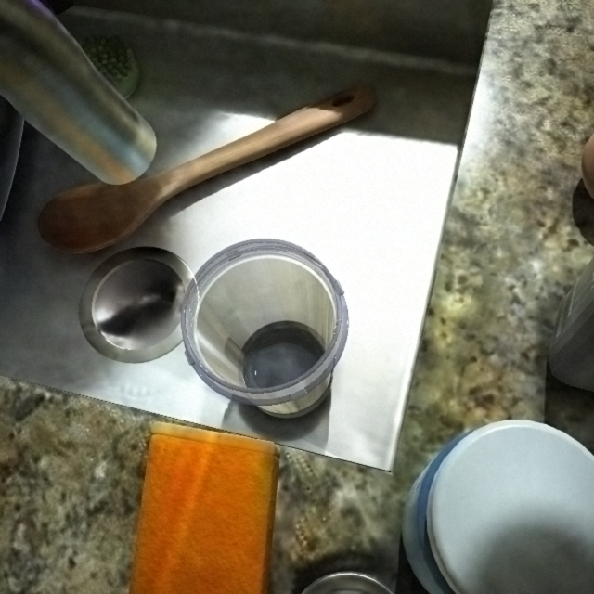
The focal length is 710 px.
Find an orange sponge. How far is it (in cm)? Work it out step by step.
Position in the image: (217, 507)
Endpoints: (141, 507), (273, 525)
Span in the image = √((273 - 141)² + (525 - 507)²) = 133 px
True span ≈ 7.0 cm
Distance = focal length · true span / span in the image = 710 · 7.0 / 133 = 37.4 cm
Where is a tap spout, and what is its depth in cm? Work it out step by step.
Position in the image: (89, 135)
Endpoints: (29, 123), (94, 66)
Span in the image = √((94 - 29)² + (123 - 66)²) = 86 px
True span ≈ 2.3 cm
Distance = focal length · true span / span in the image = 710 · 2.3 / 86 = 19.0 cm
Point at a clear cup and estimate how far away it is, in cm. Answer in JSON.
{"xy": [261, 311], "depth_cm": 53.3}
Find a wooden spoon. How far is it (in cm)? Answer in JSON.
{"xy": [97, 220], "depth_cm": 62.5}
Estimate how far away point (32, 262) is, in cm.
63.1
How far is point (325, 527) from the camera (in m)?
0.385
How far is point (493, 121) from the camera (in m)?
0.458
